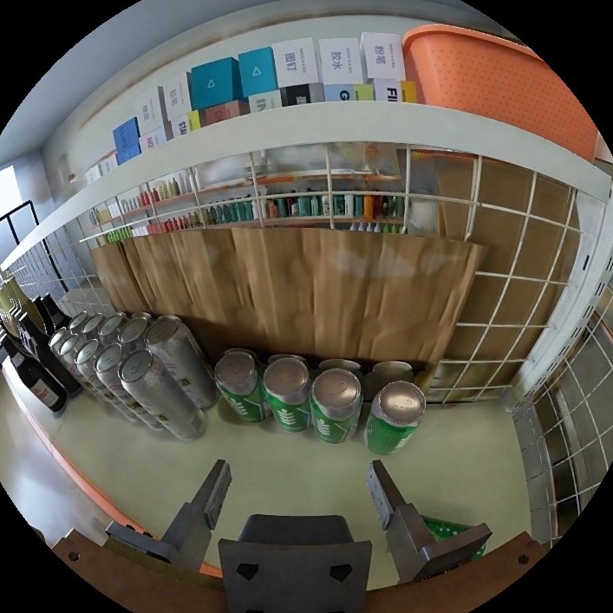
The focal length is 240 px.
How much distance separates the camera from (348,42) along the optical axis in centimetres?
12.4

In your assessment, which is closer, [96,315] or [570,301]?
[570,301]

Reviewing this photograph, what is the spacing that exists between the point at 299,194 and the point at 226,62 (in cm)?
18.1

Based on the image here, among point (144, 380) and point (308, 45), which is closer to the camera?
point (308, 45)

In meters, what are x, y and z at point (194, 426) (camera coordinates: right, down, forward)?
(-0.167, 0.180, 0.301)

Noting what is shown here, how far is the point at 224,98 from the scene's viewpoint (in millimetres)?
172

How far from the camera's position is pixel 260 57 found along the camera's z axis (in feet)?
0.46

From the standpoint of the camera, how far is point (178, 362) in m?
0.28

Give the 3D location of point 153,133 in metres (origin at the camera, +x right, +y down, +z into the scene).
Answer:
(-0.184, -0.213, 0.195)

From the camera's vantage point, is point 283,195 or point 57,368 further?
point 57,368

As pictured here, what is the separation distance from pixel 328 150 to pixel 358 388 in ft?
0.77

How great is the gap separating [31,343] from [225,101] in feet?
2.25

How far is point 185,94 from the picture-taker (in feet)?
0.54

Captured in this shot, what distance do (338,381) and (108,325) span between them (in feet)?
1.21

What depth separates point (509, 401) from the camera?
0.908ft

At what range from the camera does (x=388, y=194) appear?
165mm

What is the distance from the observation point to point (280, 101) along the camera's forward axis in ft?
0.57
